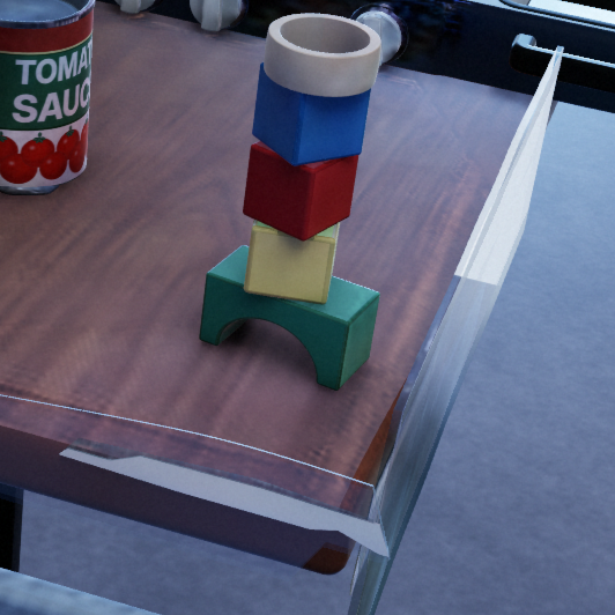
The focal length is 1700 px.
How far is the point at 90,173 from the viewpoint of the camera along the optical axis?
0.778 m

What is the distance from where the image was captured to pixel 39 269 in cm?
69.5

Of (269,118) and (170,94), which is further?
(170,94)

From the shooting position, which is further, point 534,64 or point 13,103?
point 534,64

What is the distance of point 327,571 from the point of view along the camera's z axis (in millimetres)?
582

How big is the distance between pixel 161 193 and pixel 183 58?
16.6 cm

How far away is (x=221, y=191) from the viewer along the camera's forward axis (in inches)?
30.70

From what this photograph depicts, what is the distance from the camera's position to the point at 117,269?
0.703 metres

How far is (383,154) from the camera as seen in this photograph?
0.839m

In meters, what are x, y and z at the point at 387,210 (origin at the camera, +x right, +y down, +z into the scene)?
(0.037, -0.045, 0.785)

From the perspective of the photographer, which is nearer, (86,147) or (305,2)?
(86,147)

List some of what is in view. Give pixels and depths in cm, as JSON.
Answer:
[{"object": "white ring", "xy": [347, 49], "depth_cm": 61.2}, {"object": "green arch block", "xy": [331, 353], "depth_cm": 63.6}, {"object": "yellow cube", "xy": [269, 258], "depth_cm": 62.8}, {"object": "red cube", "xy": [317, 195], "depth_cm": 61.0}]

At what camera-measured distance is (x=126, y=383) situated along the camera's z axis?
2.068 ft

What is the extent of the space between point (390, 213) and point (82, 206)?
0.142m

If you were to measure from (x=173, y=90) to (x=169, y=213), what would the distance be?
139mm

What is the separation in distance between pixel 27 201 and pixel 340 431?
20.6 centimetres

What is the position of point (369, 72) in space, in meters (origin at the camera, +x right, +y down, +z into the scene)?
(0.022, -0.082, 0.589)

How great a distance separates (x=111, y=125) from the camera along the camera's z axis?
827 mm
